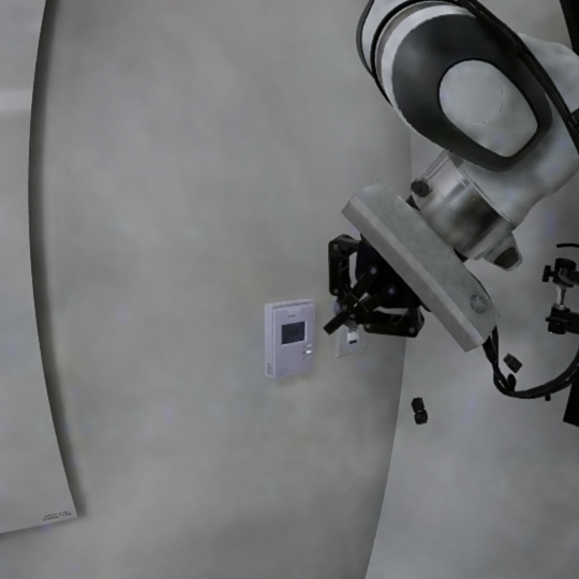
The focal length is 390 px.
distance camera the thermostat at <293, 337>
(Unit: cm) Number only.
59.7

Give me the range from the camera to the spot at pixel <412, 314>. (Unit: cm) Number only.
36.4

Tell me which of the spot at pixel <168, 540> and the spot at pixel <377, 502> is more distant from the lens.
spot at pixel <377, 502>

